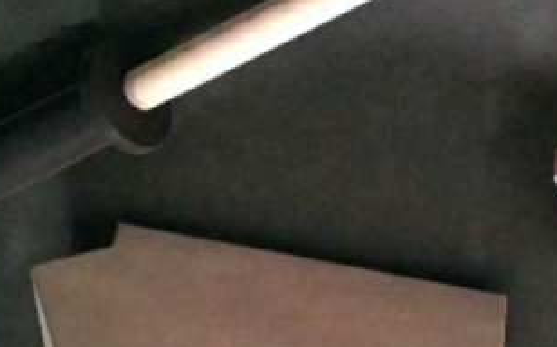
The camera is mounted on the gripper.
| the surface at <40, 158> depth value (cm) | 25 |
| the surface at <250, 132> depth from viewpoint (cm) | 26 |
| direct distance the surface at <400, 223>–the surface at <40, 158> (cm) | 8 |
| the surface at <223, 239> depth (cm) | 29 |
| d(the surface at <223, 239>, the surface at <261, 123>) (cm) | 4 |
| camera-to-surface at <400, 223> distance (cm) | 27 |
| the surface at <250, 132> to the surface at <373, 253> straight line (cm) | 4 |
